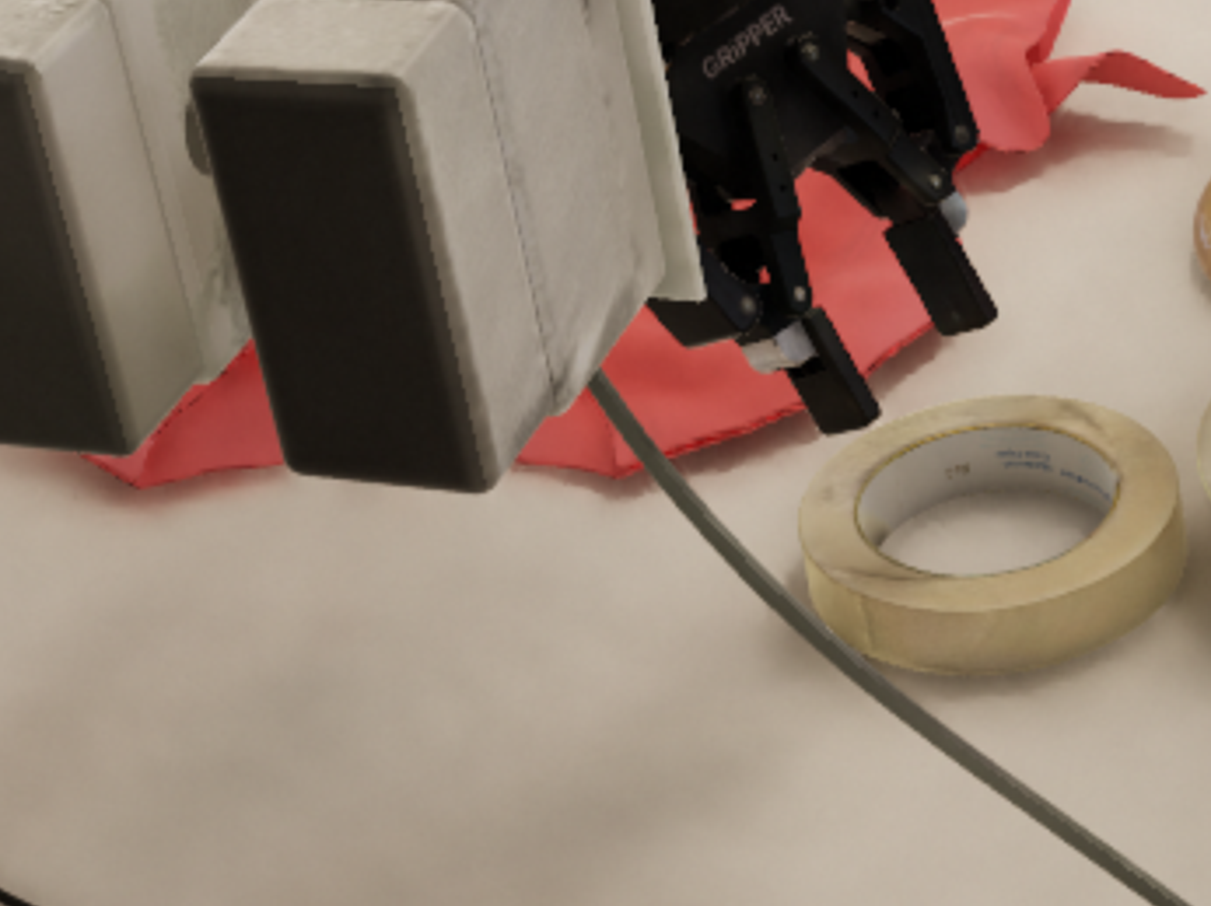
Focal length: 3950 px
<question>what depth is the cream tape roll seen at (1146, 536) at</question>
<answer>116.7 cm.</answer>
<question>From this photo, how wide is the cream tape roll seen at (1146, 536)?</question>
<answer>11.3 cm.</answer>
